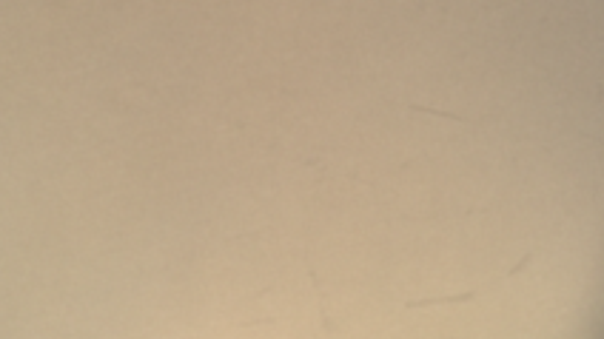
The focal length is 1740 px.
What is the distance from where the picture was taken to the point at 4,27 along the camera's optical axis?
16.08 inches

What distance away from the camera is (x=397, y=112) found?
43.1cm

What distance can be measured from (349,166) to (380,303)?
0.037 meters

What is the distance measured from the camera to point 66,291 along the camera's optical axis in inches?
16.80

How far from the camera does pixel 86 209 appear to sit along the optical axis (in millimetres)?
423

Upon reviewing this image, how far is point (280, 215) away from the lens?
43.2 centimetres

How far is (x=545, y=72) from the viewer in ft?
1.426

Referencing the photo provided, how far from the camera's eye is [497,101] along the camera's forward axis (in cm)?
43.4

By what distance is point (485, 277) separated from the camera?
17.52 inches

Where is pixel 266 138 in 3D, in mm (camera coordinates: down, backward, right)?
(-8, -426, -9)

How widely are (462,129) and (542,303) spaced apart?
51 mm

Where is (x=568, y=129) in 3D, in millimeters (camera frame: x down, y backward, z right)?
(-10, -439, 66)

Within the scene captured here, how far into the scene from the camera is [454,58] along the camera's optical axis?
43.0 centimetres

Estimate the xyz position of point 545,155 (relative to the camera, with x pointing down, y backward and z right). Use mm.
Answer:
(-4, -440, 60)
